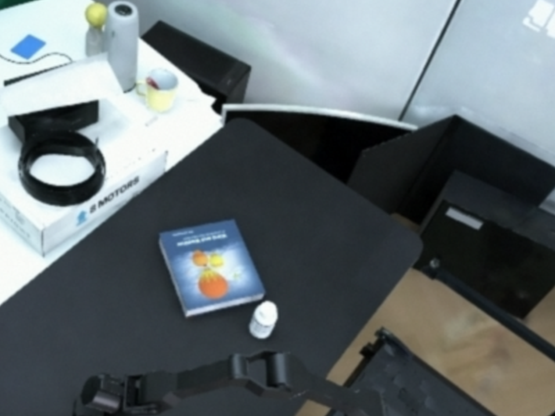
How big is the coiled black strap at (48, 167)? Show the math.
Real span ≈ 21.2 cm
Edges: (18, 167), (105, 167)
Span in the image = 105 − 18 = 87 px
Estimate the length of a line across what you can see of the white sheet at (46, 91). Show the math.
Real span ≈ 29.8 cm
Edges: (1, 105), (113, 73)
Span in the image = √((113 − 1)² + (105 − 73)²) = 116 px
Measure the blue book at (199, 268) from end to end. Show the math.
Real span ≈ 21.2 cm
Edges: (170, 276), (250, 256)
Span in the image = √((250 − 170)² + (276 − 256)²) = 82 px
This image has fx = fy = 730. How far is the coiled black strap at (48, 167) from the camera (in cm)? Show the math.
Depth = focal length × real span ÷ span in the image = 730 × 21.2 ÷ 87 = 177.9 cm
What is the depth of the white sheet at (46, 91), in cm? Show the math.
Depth = focal length × real span ÷ span in the image = 730 × 29.8 ÷ 116 = 187.5 cm
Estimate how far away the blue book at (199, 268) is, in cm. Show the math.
Depth = focal length × real span ÷ span in the image = 730 × 21.2 ÷ 82 = 188.7 cm
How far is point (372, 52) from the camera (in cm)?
268.1
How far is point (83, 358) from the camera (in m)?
1.666
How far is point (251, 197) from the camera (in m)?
2.040
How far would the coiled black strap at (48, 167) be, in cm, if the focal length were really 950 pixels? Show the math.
Depth = focal length × real span ÷ span in the image = 950 × 21.2 ÷ 87 = 231.5 cm
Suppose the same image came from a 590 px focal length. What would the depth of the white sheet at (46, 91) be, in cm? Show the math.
Depth = focal length × real span ÷ span in the image = 590 × 29.8 ÷ 116 = 151.6 cm
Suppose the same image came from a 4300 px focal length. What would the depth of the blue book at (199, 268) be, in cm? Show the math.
Depth = focal length × real span ÷ span in the image = 4300 × 21.2 ÷ 82 = 1111.7 cm
